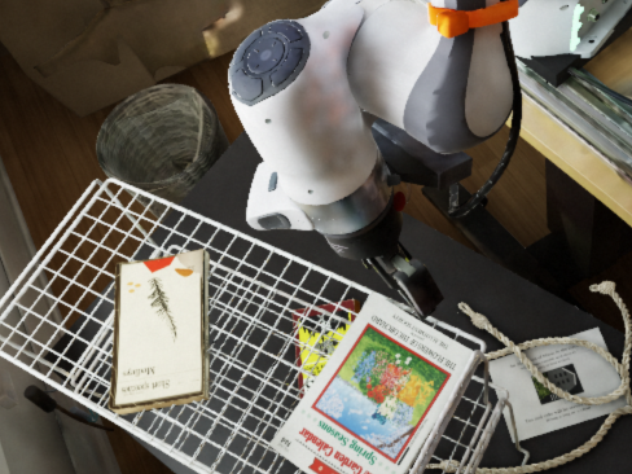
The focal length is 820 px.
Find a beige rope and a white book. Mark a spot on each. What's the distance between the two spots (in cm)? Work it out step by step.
Beige rope: pixel (521, 470), depth ≈ 113.8 cm
White book: pixel (159, 315), depth ≈ 92.5 cm
Gap across the image ≈ 50.5 cm
Depth gap = 113.8 − 92.5 = 21.3 cm
Distance = √(gap across the image² + depth gap²) = √(50.5² + 21.3²) = 54.8 cm
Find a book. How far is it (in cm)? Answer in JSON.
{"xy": [363, 381], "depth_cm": 84.6}
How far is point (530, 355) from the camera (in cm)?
122.7
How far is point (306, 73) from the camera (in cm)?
57.9
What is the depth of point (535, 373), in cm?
120.1
